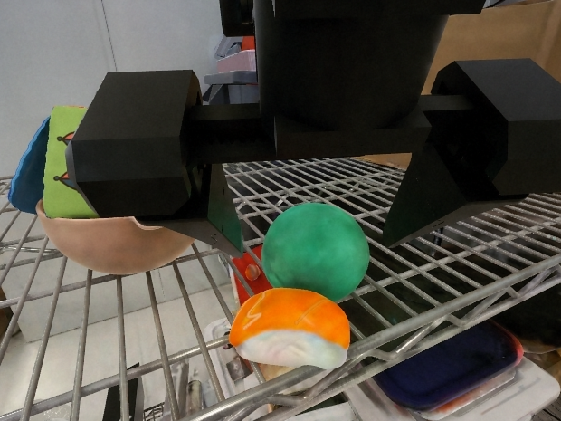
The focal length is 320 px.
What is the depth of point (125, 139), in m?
0.102
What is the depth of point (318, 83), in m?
0.089
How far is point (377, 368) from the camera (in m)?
0.184
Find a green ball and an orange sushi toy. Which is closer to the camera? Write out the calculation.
Green ball: pixel (307, 262), depth ≈ 17.6 cm
Orange sushi toy: pixel (292, 323), depth ≈ 15.1 cm
Comparison: 15.1 < 17.6
Closer to the camera: orange sushi toy
